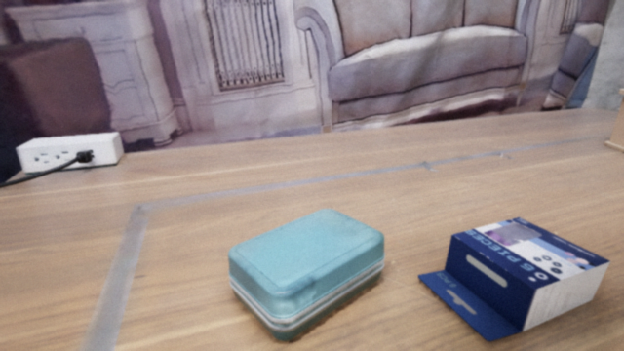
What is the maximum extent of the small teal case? The span of the small teal case along its longest direction is 12.2 centimetres.
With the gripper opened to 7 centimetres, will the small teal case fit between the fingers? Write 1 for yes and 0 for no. 0
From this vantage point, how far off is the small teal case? The small teal case lies at roughly 25.9 centimetres from the camera.
